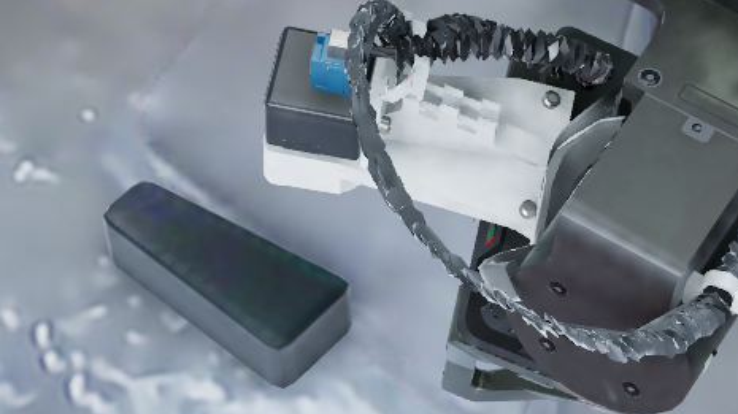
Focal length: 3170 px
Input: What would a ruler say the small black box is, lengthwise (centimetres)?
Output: ~9.3 cm
